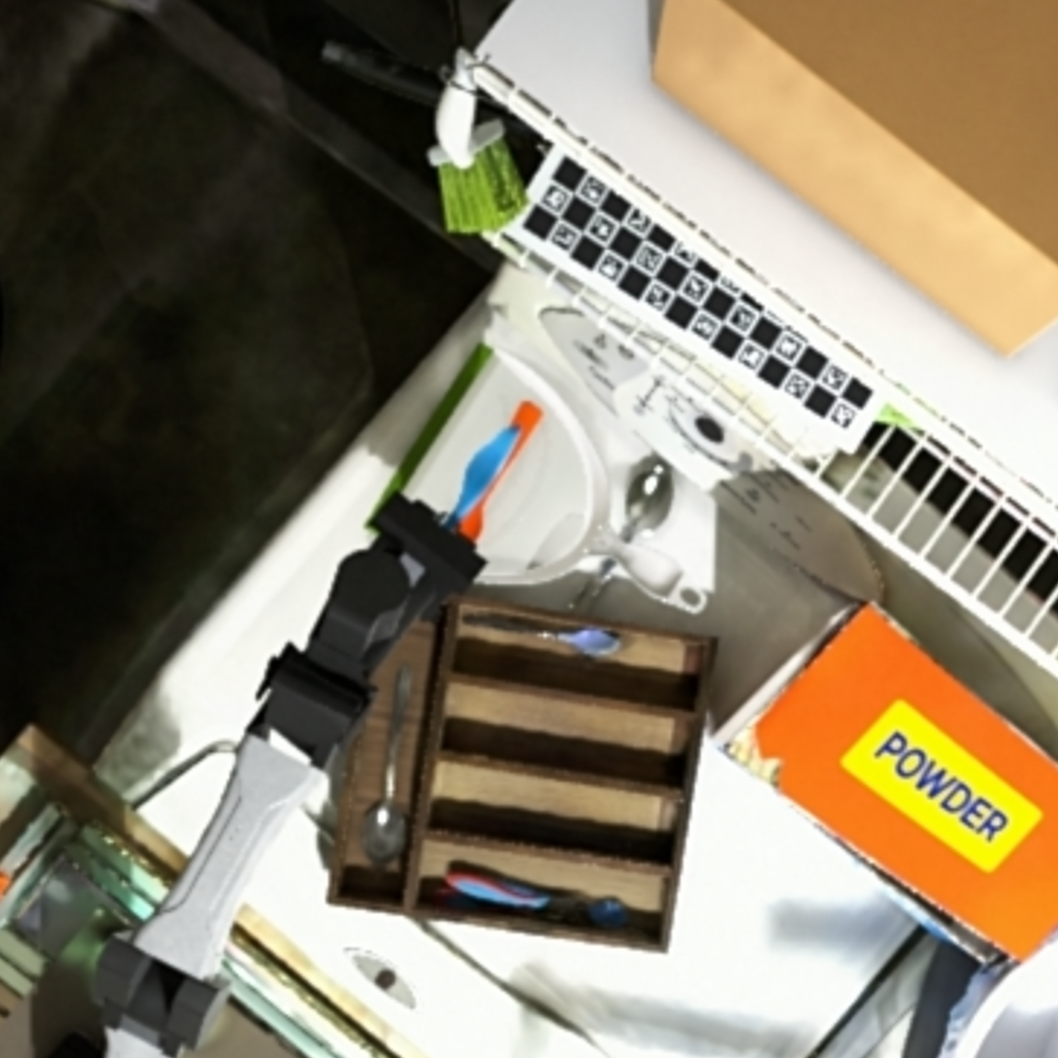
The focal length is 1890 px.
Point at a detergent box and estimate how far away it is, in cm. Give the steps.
Pixel: (975, 885)
Edge pixels: (857, 868), (995, 709)
Size in pixels = sqrt((995 - 857)^2 + (868 - 709)^2) = 211 px
Actual size: about 16.7 cm
Depth = focal length * actual size / size in pixels = 1890 * 16.7 / 211 = 149.6 cm
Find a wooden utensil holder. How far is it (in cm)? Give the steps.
Pixel: (481, 789)
Edge pixels: (496, 929), (547, 610)
Size in pixels = sqrt((547 - 496)^2 + (929 - 610)^2) = 323 px
Actual size: about 29.2 cm
Depth = focal length * actual size / size in pixels = 1890 * 29.2 / 323 = 170.9 cm
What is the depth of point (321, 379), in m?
2.638
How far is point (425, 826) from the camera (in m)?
1.685
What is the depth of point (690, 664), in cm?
173.2
